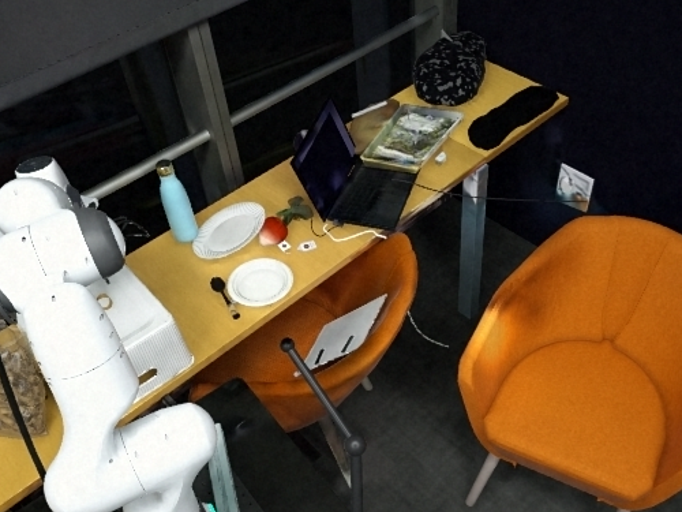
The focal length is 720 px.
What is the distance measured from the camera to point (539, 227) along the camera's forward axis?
291.8cm

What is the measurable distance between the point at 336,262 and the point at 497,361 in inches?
20.44

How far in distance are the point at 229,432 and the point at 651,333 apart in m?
1.183

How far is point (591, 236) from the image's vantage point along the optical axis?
1965 mm

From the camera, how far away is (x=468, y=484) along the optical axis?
2.281m

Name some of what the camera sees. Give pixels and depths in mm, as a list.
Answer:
- light grey board (341, 331): 2038 mm
- black cloth (538, 98): 2420 mm
- rucksack (435, 78): 2410 mm
- chair (643, 350): 1991 mm
- rectangular container (392, 145): 2263 mm
- black laptop (351, 201): 2131 mm

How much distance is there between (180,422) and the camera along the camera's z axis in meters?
1.101

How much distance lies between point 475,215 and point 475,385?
2.303 feet

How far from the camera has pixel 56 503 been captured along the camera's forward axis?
1051 millimetres

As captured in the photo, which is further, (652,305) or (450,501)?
(450,501)

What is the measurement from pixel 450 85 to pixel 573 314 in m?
0.862

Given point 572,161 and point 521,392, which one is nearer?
point 521,392

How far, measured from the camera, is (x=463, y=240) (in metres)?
2.507

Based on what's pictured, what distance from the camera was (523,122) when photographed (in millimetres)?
2332

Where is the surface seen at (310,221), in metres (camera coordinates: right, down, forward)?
(-0.088, -0.098, 2.105)

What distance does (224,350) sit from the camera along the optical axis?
71.82 inches

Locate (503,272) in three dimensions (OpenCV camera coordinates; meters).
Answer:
(0.664, 0.067, 2.906)

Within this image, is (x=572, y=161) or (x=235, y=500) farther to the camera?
(x=572, y=161)
